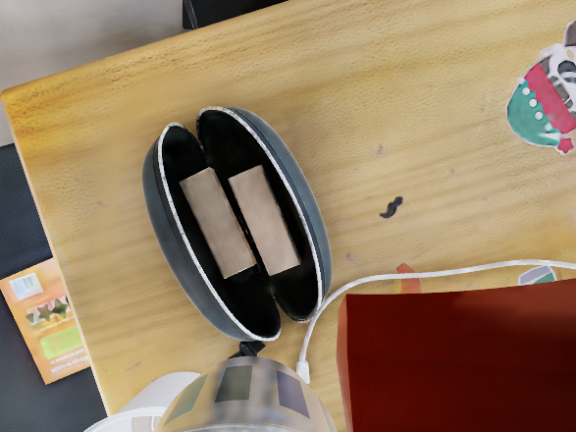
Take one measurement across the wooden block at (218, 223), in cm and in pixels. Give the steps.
Physical size ≈ 7.5 cm
Edges: (195, 173), (240, 270)
Size in pixels = √((240 - 195)² + (270 - 173)²) = 107 px
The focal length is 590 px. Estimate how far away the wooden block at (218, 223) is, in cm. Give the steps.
Depth = focal length × physical size / size in pixels = 590 × 7.5 / 107 = 41.4 cm
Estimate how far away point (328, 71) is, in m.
0.43
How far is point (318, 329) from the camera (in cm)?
45.1
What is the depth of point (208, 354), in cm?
45.3
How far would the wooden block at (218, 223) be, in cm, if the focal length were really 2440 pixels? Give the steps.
Depth = focal length × physical size / size in pixels = 2440 × 7.5 / 107 = 171.0 cm
